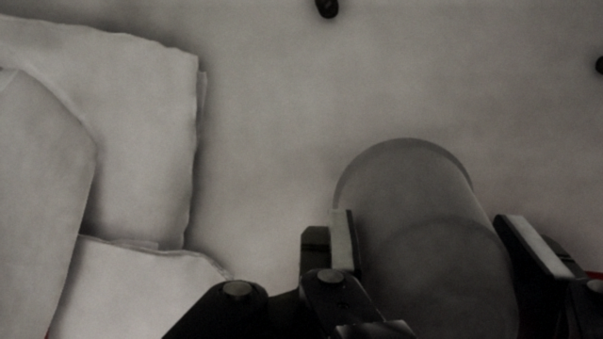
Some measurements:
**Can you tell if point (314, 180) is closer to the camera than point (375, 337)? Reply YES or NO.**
NO

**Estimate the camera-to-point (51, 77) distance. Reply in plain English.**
21.4 centimetres or so.

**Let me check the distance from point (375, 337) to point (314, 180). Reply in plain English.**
About 15.1 centimetres apart.

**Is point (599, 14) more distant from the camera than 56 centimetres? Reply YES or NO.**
NO

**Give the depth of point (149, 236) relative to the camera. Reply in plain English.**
It's 24.4 centimetres away.

